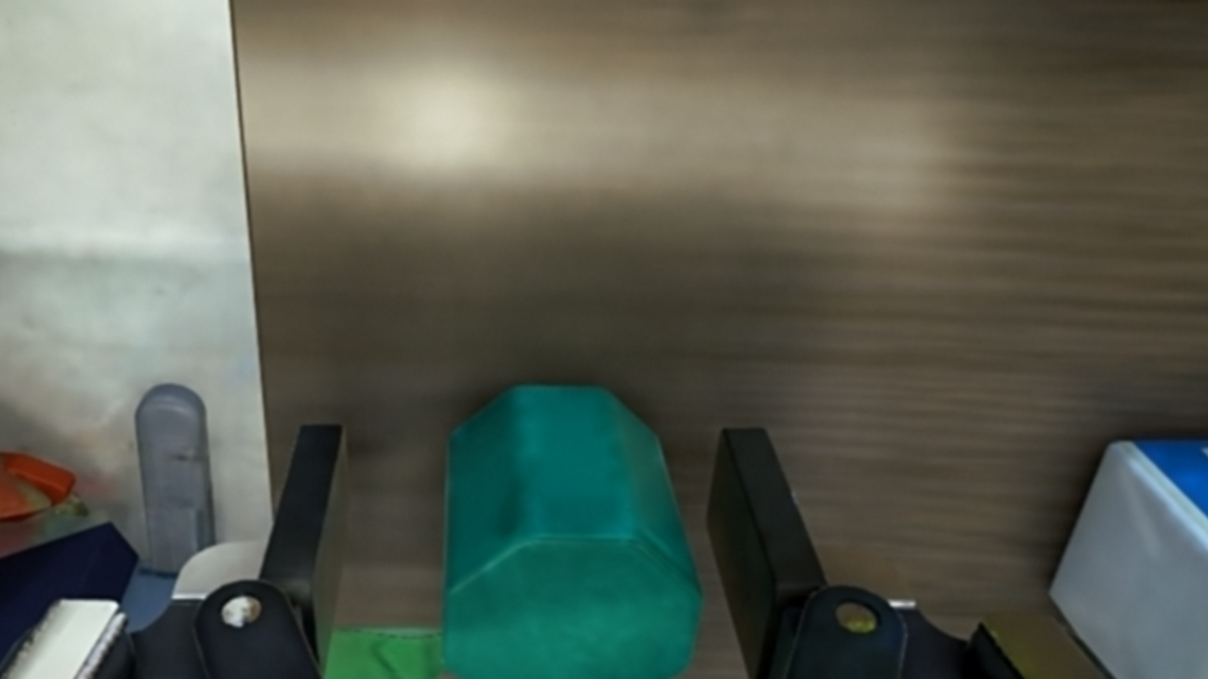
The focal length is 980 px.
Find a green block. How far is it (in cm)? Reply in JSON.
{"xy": [535, 614], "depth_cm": 14.4}
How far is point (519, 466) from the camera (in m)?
0.15
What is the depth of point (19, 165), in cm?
87.5
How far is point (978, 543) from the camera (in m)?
0.19
